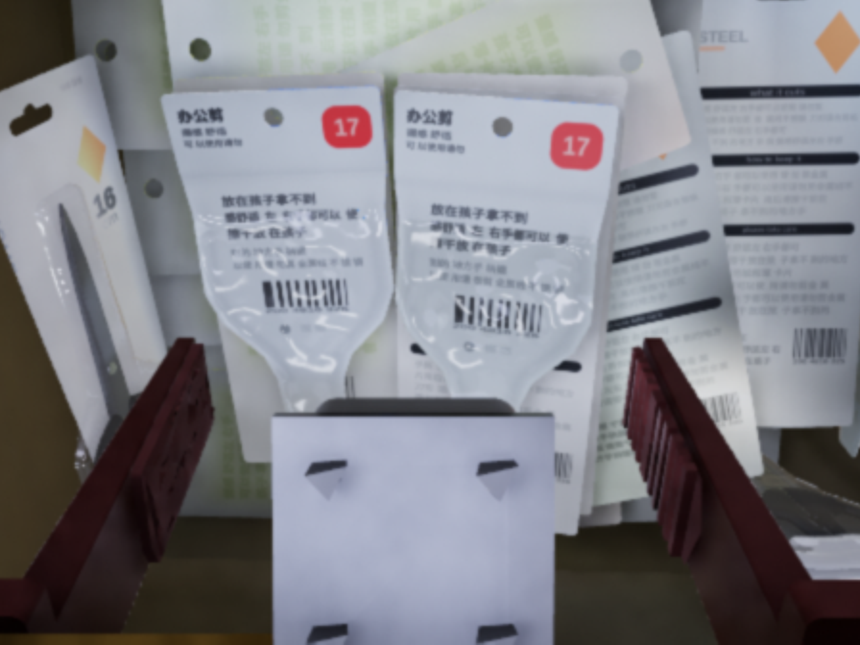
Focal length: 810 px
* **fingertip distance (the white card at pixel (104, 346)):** 8.1 inches.
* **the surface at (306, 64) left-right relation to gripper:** Left.
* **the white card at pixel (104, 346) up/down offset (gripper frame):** 3.0 inches down.
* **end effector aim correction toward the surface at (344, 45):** 1.2 inches left; 1.5 inches up.
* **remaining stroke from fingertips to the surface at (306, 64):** 7.2 inches.
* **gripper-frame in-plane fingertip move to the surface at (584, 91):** 2.4 inches right; 1.1 inches up.
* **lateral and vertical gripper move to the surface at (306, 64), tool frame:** 1.9 inches left; 1.2 inches up.
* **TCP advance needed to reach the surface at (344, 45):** 7.2 inches.
